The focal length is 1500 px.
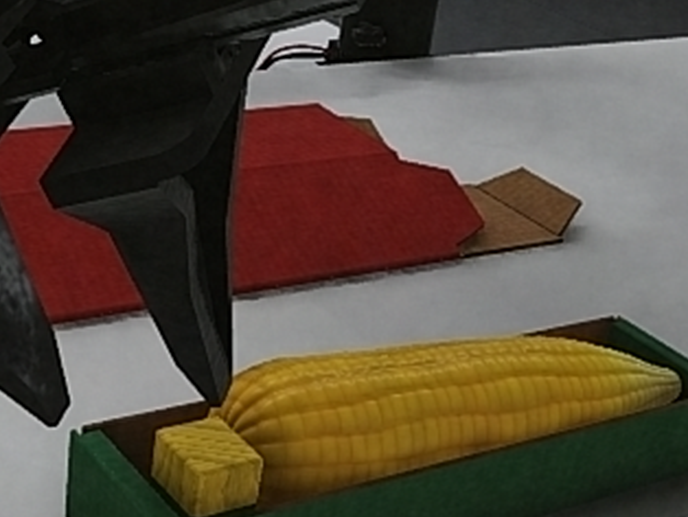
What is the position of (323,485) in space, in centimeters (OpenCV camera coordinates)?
(-0.6, 6.6, 43.8)

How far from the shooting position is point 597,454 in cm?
50.1

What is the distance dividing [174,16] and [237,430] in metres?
0.196

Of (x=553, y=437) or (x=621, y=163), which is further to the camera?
(x=621, y=163)

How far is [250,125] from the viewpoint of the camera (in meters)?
0.712

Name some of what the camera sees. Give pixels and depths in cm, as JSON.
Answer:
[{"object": "carton", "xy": [320, 217], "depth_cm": 65.9}, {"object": "small yellow block", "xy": [220, 487], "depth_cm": 41.0}]

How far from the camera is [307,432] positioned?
435mm

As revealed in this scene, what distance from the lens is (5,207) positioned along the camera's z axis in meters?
0.592

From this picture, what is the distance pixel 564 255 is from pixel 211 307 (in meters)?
0.413

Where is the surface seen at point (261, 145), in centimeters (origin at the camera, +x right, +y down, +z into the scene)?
(-3.8, -5.2, 69.0)

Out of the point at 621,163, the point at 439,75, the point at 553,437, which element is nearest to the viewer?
the point at 553,437

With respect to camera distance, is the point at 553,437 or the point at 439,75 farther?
the point at 439,75

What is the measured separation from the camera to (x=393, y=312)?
2.050 ft

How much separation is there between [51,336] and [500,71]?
666 mm

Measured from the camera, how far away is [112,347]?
1.839 feet

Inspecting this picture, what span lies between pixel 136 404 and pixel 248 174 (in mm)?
164

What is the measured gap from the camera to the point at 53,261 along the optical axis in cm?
58.3

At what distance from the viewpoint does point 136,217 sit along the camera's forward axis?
27.2 centimetres
